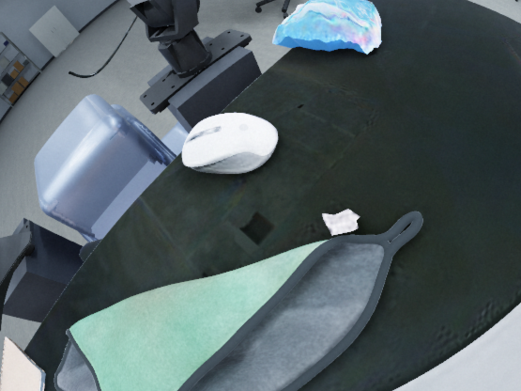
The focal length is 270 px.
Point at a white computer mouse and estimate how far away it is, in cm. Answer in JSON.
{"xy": [252, 143], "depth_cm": 23.1}
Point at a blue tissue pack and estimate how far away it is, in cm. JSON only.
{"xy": [344, 25], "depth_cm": 25.7}
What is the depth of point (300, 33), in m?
0.281
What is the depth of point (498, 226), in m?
0.147
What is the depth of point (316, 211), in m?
0.213
